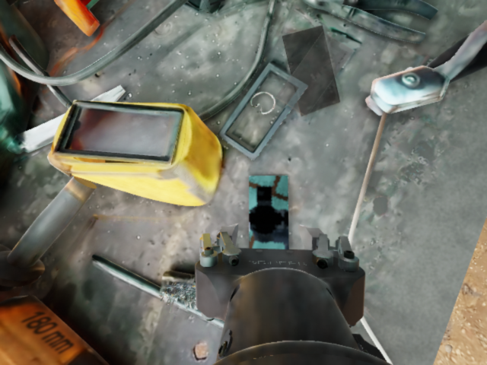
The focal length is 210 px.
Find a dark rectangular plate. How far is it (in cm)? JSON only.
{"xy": [310, 36], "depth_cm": 27.9}
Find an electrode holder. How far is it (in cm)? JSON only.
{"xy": [463, 52], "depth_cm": 20.9}
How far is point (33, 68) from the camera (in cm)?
25.9
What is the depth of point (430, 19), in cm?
26.5
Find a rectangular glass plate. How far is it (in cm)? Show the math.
Location: (264, 211)
Opposite edges: (249, 212), (288, 212)
Apparent size = 288 − 249 = 39 px
Real size ≈ 5.1 cm
Distance = focal length × real size ÷ apparent size = 210 × 5.1 ÷ 39 = 27.5 cm
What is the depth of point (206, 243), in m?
0.132
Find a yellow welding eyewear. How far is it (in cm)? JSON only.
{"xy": [173, 157], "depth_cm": 20.1}
